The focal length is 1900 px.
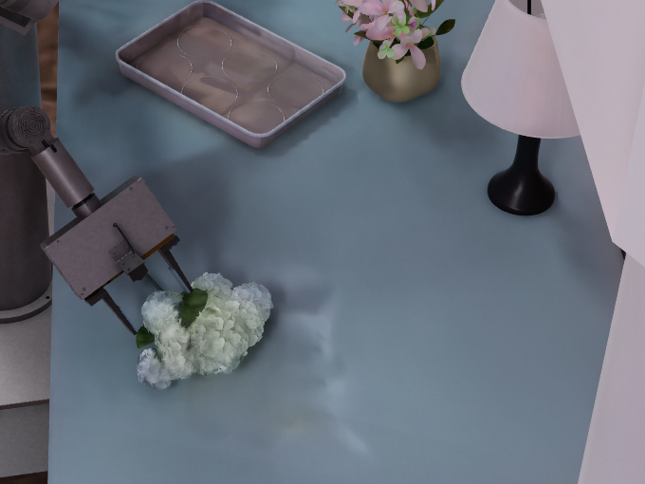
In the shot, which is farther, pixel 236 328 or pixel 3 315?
pixel 3 315

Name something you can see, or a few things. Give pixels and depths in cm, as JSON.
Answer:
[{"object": "tray", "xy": [230, 69], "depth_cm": 296.2}, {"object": "potted pink flowers", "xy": [393, 75], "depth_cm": 288.6}]

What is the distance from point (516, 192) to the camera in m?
2.73

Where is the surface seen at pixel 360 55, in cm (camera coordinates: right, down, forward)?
(6.1, -29.5, 301.0)

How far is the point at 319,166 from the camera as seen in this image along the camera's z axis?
279.8cm

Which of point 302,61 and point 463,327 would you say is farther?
point 302,61

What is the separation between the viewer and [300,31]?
10.008 ft

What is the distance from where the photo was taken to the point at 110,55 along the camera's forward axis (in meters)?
2.98

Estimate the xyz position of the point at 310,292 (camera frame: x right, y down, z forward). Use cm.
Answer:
(-1.6, 6.9, 259.4)

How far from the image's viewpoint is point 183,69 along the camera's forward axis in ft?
9.70

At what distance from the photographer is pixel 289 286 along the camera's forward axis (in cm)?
260.2

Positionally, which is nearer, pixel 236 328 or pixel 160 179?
pixel 236 328

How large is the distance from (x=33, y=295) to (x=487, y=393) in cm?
85.6

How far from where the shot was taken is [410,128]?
2876 millimetres

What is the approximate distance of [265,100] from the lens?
9.540ft

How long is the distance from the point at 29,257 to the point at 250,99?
1.381 feet

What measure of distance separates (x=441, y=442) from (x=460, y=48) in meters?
0.85

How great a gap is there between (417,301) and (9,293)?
0.72 m
